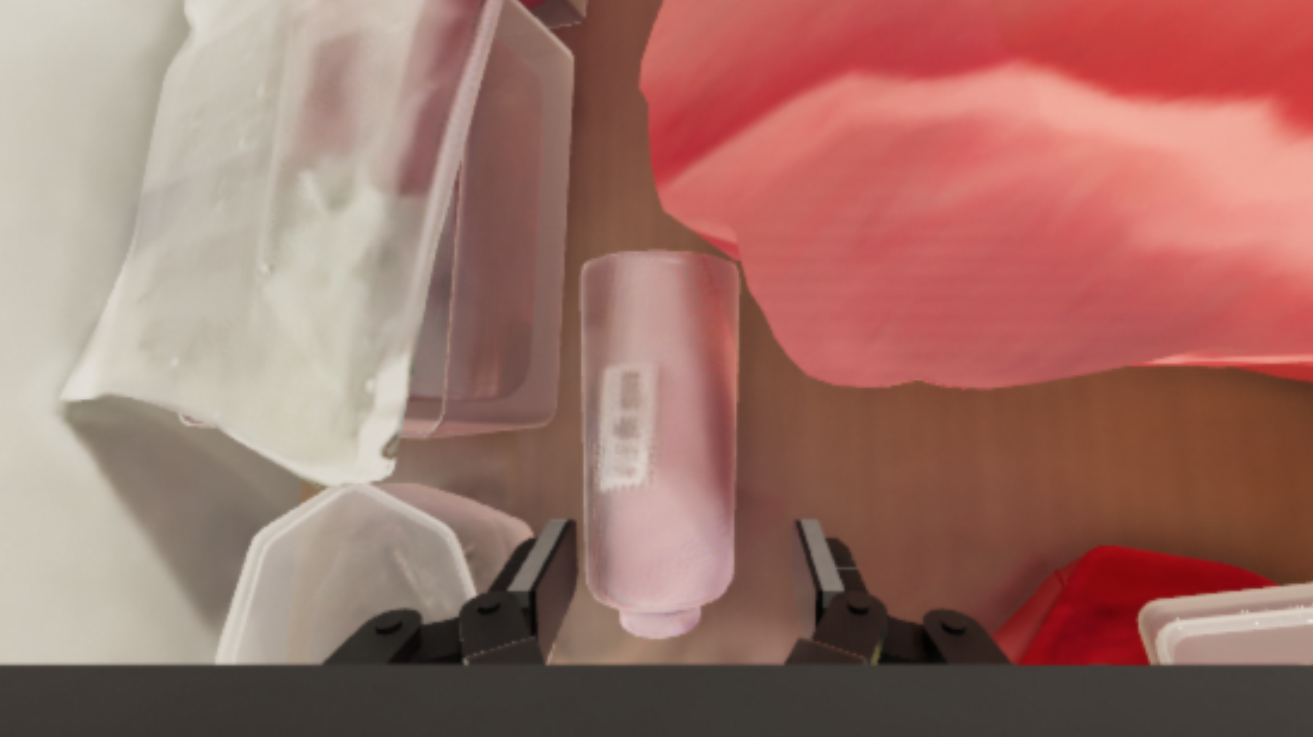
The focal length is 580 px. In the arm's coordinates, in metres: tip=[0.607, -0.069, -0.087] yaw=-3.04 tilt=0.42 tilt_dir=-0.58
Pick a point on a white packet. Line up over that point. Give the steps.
White packet: pixel (326, 264)
Going straight down, the gripper lands at: (688, 548)
Offset right in the picture ≈ -0.091 m
Offset up in the picture ≈ 0.082 m
Picture right, in the arm's axes = (cos(yaw), sin(yaw)) = (cos(-3.04), sin(-3.04)) = (-0.995, -0.101)
Picture up, in the arm's axes = (-sin(yaw), cos(yaw)) = (0.101, -0.995)
Move = offset right * picture right + offset up * picture up = -0.091 * (-0.995, -0.101) + 0.082 * (0.101, -0.995) = (0.099, -0.072) m
Goal = tip + move = (0.607, -0.069) + (0.099, -0.072) = (0.706, -0.141) m
Distance to move = sqrt(0.099^2 + (-0.072)^2) = 0.122 m
Lined up to begin with (within 0.02 m)? 0.122 >= 0.02, so no
